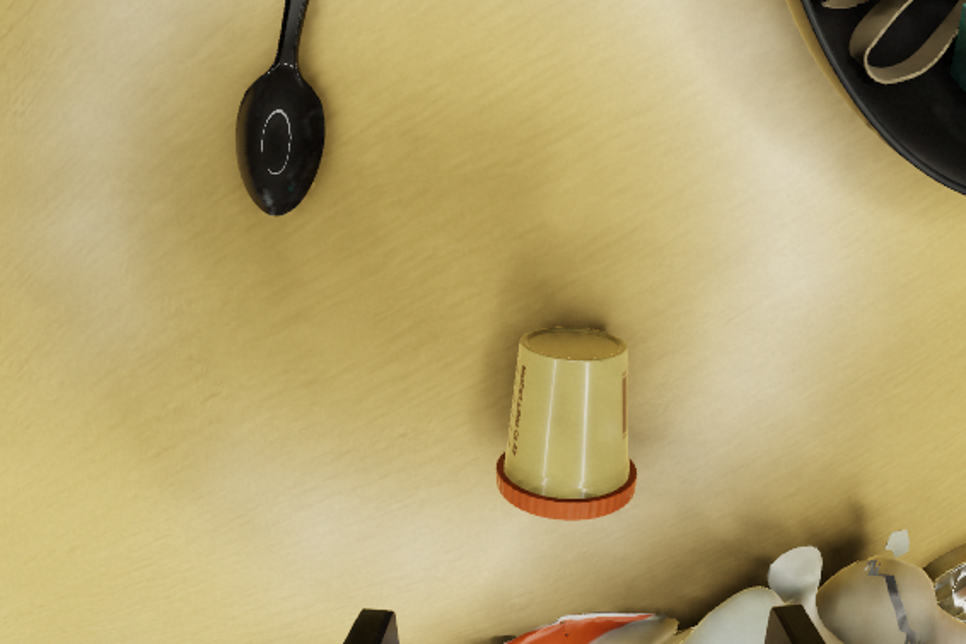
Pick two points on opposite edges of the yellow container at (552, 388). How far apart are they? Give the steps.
Physical size ~ 3.9 cm
Edges: (512, 409), (627, 416)
Size in pixels = sqrt((627 - 512)**2 + (416 - 409)**2) = 115 px
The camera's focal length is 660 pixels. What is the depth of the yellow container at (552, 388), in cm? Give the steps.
Depth = focal length * physical size / size in pixels = 660 * 3.9 / 115 = 22.4 cm
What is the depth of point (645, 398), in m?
0.25
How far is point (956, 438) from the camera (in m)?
0.26
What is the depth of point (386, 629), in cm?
11.3
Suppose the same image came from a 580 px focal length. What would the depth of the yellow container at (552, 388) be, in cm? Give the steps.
Depth = focal length * physical size / size in pixels = 580 * 3.9 / 115 = 19.7 cm
